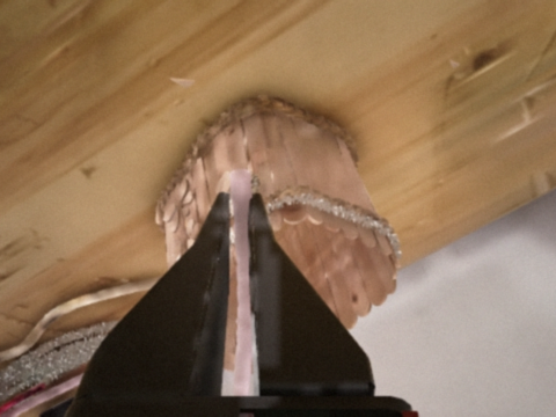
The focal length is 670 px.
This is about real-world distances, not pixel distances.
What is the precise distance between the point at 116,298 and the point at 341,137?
18.4 centimetres

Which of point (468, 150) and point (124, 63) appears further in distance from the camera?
point (468, 150)

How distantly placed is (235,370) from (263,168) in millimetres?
105

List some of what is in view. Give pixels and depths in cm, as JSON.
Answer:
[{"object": "thin red strip", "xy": [28, 393], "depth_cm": 46.3}, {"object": "pink pipe cleaner", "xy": [51, 394], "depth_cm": 46.9}]

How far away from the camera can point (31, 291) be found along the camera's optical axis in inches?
16.24

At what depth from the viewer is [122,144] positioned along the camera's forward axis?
0.35 metres

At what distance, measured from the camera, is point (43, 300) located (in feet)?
1.38

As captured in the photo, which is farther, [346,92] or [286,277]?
[346,92]

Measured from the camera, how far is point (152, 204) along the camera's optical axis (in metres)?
0.38

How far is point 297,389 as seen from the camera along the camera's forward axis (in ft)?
0.39

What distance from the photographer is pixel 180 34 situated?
31.0 centimetres

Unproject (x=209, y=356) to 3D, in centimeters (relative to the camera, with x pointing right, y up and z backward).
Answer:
(-1.5, -3.2, -14.5)

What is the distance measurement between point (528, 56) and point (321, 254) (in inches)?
5.99

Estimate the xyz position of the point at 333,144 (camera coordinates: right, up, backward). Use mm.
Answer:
(29, 34, -351)

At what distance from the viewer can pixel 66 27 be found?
298 millimetres

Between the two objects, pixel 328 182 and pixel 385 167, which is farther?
pixel 385 167

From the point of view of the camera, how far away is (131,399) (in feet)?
0.38

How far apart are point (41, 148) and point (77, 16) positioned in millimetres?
78
